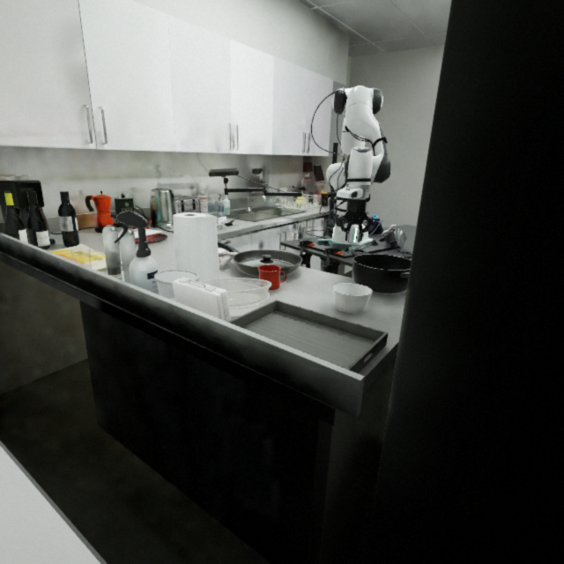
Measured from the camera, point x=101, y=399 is 1.9 m away.
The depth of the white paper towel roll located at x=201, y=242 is 1.3 m.
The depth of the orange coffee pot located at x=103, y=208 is 2.3 m.
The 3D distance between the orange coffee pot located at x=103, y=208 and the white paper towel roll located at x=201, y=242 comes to 1.3 m.
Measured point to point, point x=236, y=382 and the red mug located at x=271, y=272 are 0.4 m apart.
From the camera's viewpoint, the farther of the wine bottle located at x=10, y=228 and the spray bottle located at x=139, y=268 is the wine bottle.
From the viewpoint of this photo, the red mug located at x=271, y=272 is 1.4 m away.
